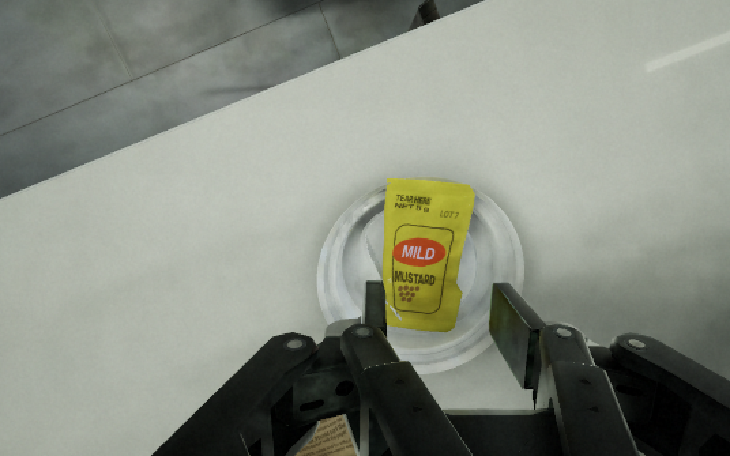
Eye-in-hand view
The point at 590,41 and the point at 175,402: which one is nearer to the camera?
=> the point at 590,41
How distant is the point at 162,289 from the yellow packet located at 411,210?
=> 126 mm
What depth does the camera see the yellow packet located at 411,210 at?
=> 180 mm
